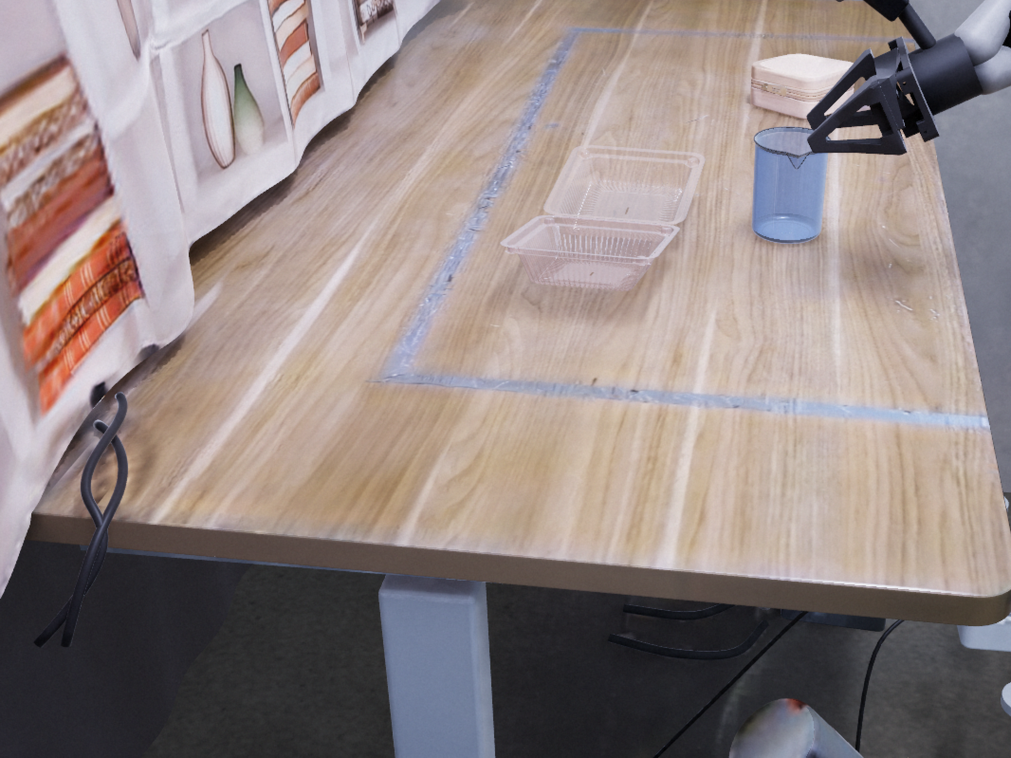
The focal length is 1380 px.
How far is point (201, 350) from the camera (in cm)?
113.6
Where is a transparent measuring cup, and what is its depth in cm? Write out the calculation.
Location: (778, 153)
Endpoints: (787, 243), (791, 126)
Size in pixels = √((791 − 787)² + (243 − 126)²) = 117 px
Actual size ≈ 11.6 cm
Depth = focal length × actual size ÷ size in pixels = 1380 × 11.6 ÷ 117 = 136.8 cm
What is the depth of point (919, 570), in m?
0.876
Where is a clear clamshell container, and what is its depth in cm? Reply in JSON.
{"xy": [580, 219], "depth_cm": 129.7}
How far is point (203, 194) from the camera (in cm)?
126.0
